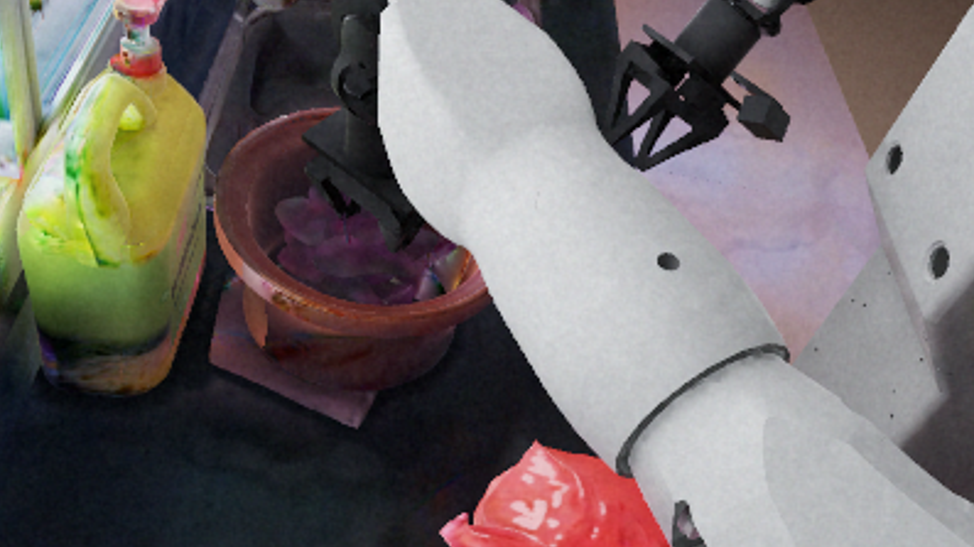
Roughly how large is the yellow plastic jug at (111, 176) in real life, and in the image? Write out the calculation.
True size ≈ 27.0 cm
Endpoints: (111, 58), (111, 396)
Size in the image = 396 − 58 = 338 px
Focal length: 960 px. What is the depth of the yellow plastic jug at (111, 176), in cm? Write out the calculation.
Distance from the camera = focal length × true size ÷ size in the image = 960 × 27.0 ÷ 338 = 76.7 cm
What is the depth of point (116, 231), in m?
0.660
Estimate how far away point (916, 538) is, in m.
0.335
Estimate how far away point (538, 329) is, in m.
0.439
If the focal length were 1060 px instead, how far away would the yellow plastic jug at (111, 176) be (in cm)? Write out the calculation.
Distance from the camera = focal length × true size ÷ size in the image = 1060 × 27.0 ÷ 338 = 84.7 cm
